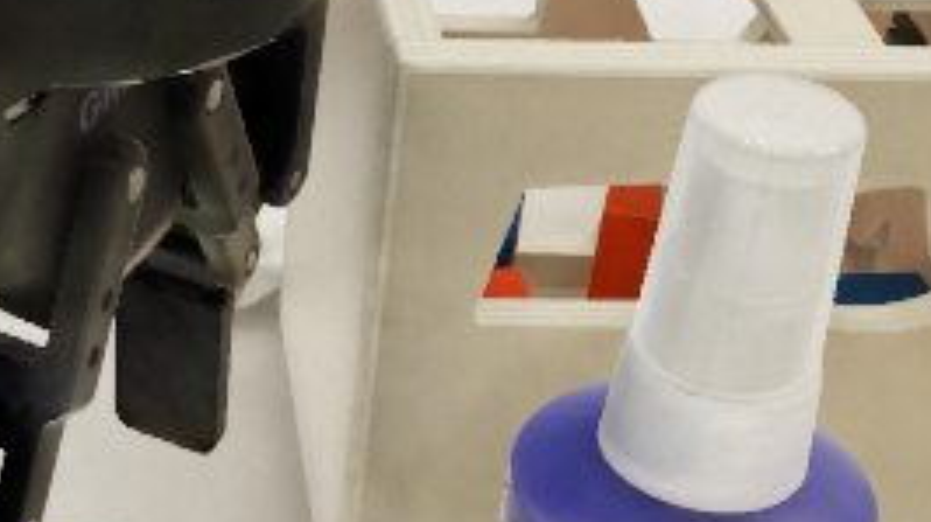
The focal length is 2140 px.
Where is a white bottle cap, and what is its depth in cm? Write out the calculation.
Location: (747, 457)
Opposite edges: (605, 405), (811, 444)
Apparent size = sqrt((811 - 605)^2 + (444 - 405)^2) = 210 px
Actual size: about 2.7 cm
Depth = focal length * actual size / apparent size = 2140 * 2.7 / 210 = 27.5 cm
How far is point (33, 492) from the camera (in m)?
0.327
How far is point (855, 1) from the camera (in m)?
0.438
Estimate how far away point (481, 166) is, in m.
0.391
